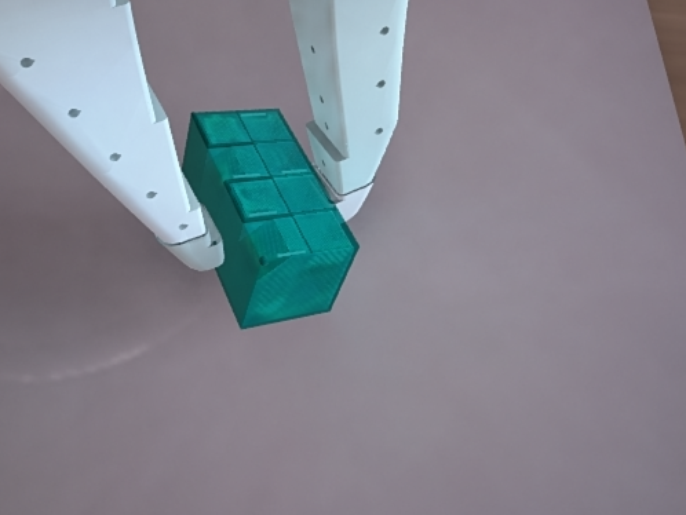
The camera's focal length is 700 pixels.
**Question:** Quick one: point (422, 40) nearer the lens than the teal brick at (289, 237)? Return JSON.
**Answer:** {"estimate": false}

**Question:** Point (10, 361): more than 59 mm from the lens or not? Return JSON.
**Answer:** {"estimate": true}

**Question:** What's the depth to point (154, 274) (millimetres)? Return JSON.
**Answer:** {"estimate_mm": 152}

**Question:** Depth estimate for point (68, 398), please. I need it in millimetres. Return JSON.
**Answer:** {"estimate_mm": 135}

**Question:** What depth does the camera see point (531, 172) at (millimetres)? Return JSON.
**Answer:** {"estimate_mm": 176}

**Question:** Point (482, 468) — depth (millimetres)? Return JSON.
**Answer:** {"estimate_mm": 131}

